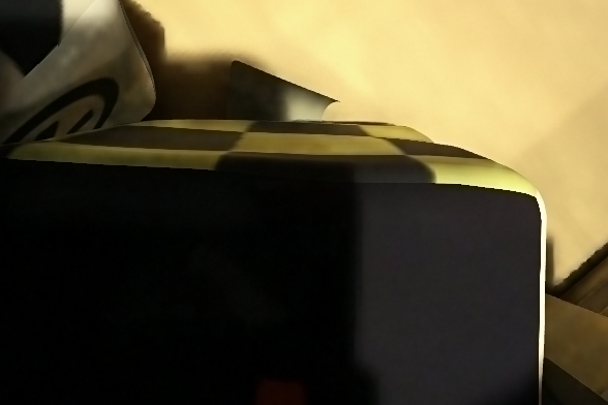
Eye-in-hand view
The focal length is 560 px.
gap between jaw tips and the spot at x=354, y=102 (inches)? Leave out the unit. 3.4
How far from the tips of my gripper is the spot at x=604, y=28 (inches)? Leave out the unit. 5.7
